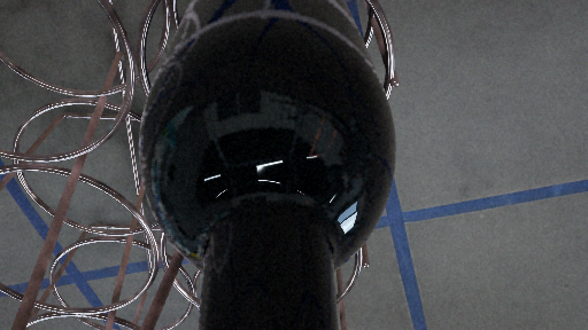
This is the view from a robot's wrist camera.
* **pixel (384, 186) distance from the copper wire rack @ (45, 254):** 105 mm
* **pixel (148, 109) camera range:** 141 mm
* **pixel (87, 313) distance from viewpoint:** 259 mm
